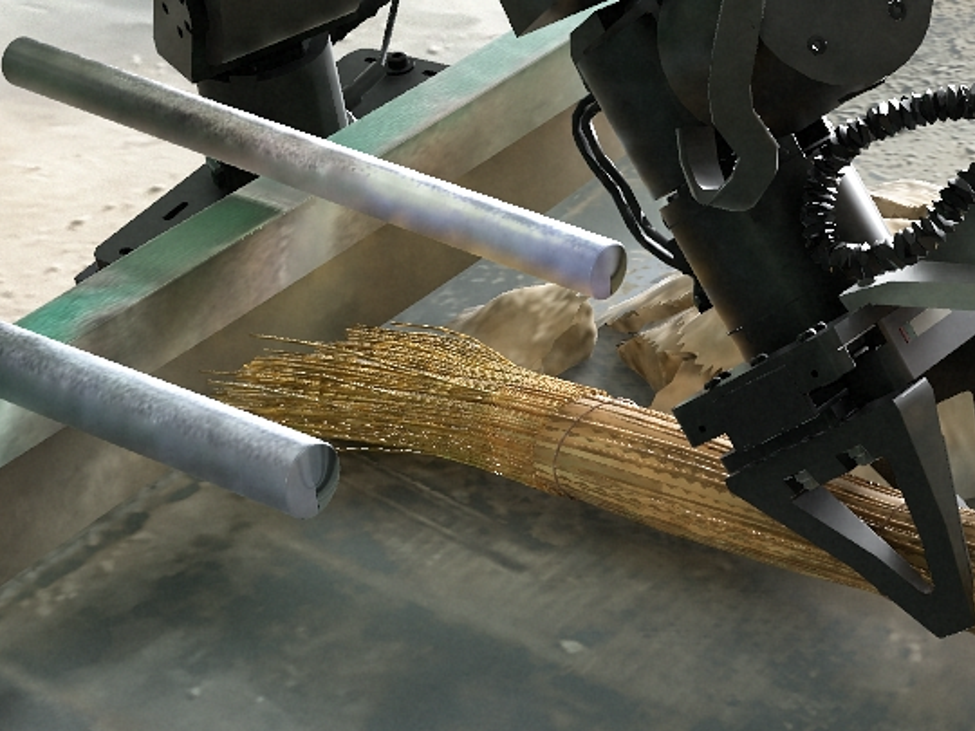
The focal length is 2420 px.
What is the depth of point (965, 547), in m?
0.71
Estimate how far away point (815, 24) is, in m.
0.63
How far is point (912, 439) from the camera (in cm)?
68.4
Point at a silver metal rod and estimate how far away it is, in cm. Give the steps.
Pixel: (320, 166)
Edge pixels: (304, 191), (323, 139)
Apparent size = √((323 − 304)² + (191 − 139)²) = 55 px
True size ≈ 2.0 cm
Distance = focal length × true size / apparent size = 2420 × 2.0 / 55 = 88.0 cm
